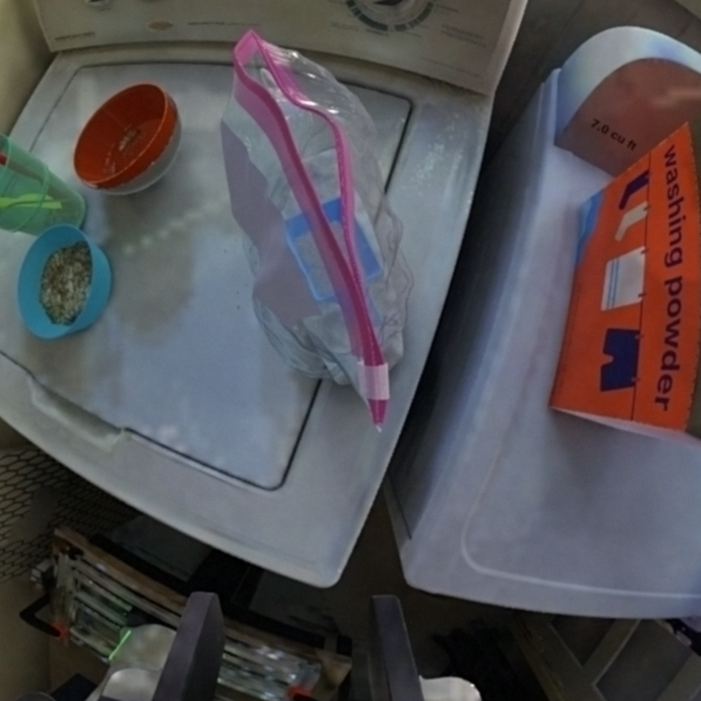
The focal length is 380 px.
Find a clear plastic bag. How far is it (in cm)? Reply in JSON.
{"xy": [275, 198], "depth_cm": 15.9}
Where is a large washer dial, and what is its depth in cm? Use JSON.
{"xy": [377, 2], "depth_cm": 25.9}
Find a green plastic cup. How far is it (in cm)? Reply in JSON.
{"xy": [15, 185], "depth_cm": 25.4}
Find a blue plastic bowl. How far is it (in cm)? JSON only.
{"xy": [31, 268], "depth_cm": 34.3}
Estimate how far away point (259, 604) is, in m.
1.249
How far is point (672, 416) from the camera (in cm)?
16.0
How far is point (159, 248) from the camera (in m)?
0.362
